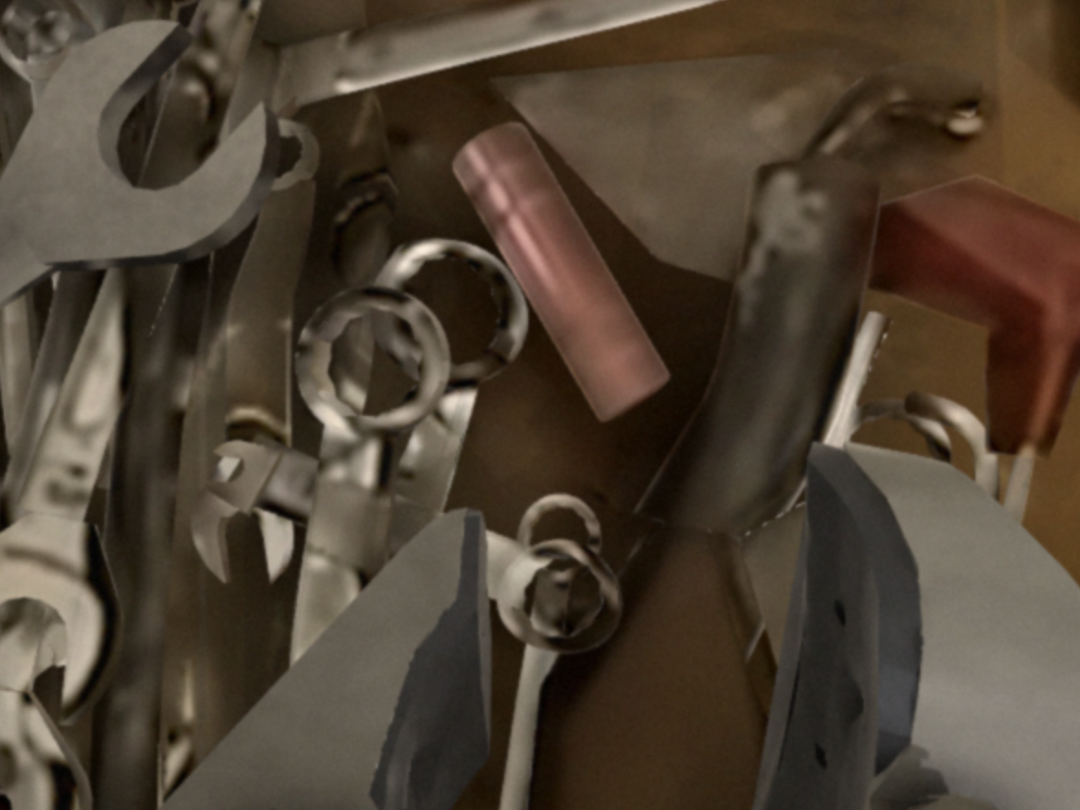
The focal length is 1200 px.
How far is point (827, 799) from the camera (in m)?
0.106
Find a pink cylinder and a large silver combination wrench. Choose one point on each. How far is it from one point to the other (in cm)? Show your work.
Pink cylinder: at (534, 220), depth: about 25.6 cm
Large silver combination wrench: at (30, 235), depth: about 23.7 cm
Difference across the image: about 9.8 cm
Depth difference = 25.6 - 23.7 = 1.9 cm
Straight-line distance = sqrt(difference across the image^2 + depth difference^2) = sqrt(9.8^2 + 1.9^2) = 10.0 cm
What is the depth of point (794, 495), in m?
0.250
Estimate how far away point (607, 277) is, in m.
0.259
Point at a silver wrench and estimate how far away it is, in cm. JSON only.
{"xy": [440, 43], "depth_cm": 27.5}
